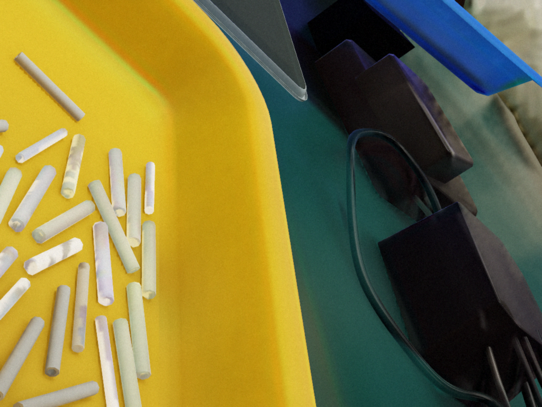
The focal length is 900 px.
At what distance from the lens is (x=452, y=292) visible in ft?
1.450

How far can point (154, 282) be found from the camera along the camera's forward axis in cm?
26.4

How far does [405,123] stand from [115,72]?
0.816 ft

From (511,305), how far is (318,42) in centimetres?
25.0

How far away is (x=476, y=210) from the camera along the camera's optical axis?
0.619m

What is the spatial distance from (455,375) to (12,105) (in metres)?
0.266

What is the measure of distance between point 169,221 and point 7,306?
3.79 inches

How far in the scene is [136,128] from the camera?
31.8 centimetres

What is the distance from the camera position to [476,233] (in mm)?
466

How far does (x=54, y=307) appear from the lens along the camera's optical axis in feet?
0.735

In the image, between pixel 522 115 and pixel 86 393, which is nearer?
pixel 86 393

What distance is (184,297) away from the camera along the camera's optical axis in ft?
0.890

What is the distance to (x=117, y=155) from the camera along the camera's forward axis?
0.947 feet

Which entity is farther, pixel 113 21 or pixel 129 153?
pixel 113 21

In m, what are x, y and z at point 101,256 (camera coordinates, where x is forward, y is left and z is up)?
(0.250, 0.047, -0.015)

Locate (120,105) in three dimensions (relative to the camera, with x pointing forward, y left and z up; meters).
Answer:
(0.318, 0.053, 0.034)

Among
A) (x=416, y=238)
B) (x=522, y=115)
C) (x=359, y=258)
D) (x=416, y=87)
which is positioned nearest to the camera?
(x=359, y=258)
